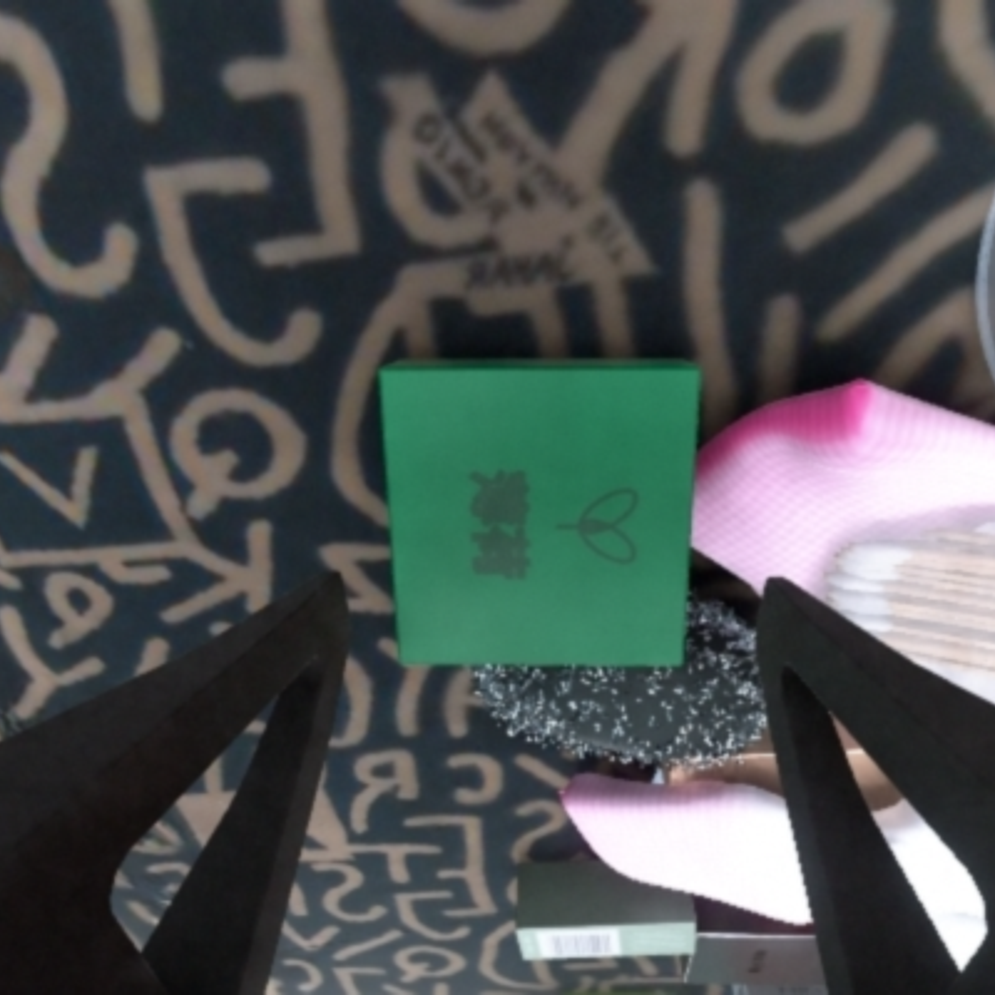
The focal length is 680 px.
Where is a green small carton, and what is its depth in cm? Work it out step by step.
Pixel: (570, 533)
Endpoints: (539, 358), (539, 664)
Span in pixels = 664 - 358 = 306 px
Physical span ≈ 6.1 cm
Distance = focal length × physical span / span in pixels = 680 × 6.1 / 306 = 13.6 cm
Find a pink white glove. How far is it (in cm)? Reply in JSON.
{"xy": [650, 839], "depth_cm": 18.6}
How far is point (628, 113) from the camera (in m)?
0.116
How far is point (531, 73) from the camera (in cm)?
11.3
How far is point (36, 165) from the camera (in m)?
0.122
